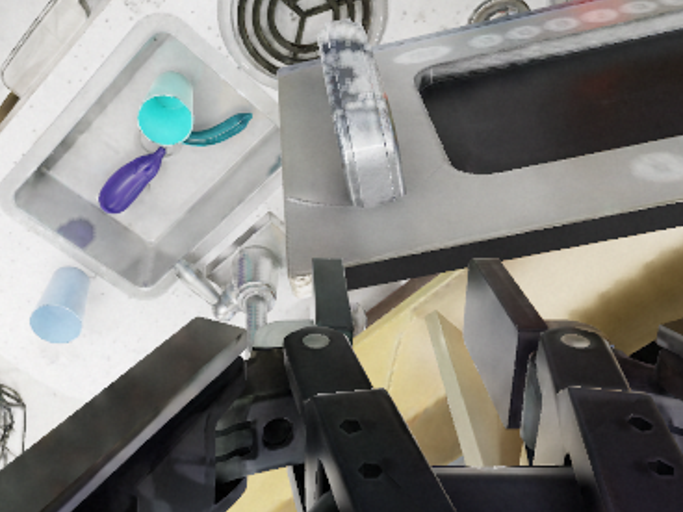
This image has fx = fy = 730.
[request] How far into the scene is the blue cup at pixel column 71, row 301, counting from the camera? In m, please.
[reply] 0.652
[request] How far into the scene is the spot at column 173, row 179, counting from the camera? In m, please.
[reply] 0.725
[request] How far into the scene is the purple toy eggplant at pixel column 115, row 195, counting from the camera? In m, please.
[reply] 0.695
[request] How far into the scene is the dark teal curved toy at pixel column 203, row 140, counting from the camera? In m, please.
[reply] 0.685
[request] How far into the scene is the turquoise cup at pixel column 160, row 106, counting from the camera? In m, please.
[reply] 0.671
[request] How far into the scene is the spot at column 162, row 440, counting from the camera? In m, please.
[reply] 0.099
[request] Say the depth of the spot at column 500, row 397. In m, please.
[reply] 0.146
